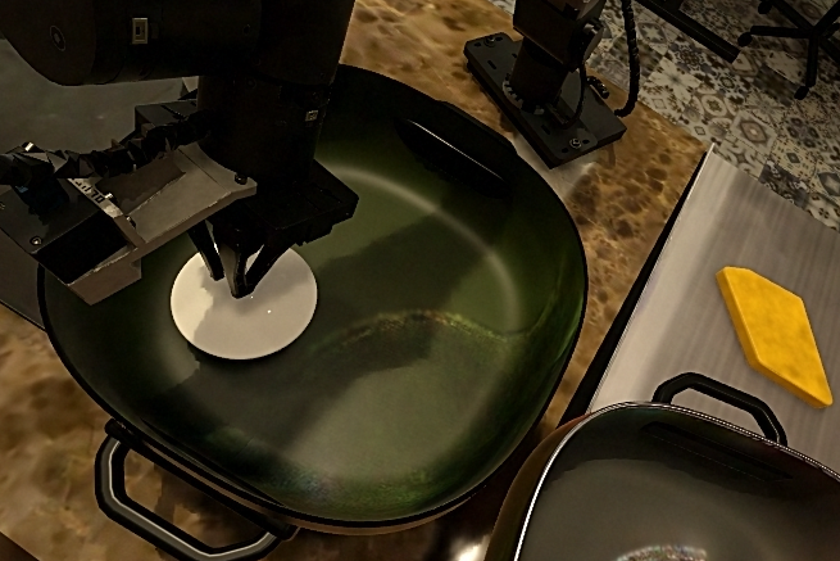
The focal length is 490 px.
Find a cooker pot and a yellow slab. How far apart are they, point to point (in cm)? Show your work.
Cooker pot: pixel (507, 535), depth ≈ 30.8 cm
Yellow slab: pixel (762, 321), depth ≈ 57.6 cm
Gap in the image plane ≈ 36.0 cm
Depth gap = 57.6 - 30.8 = 26.8 cm
Straight-line distance = √(gap in the image plane² + depth gap²) = √(36.0² + 26.8²) = 44.9 cm
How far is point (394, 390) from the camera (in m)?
0.379
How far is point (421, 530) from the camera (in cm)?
40.0
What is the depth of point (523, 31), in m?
0.497
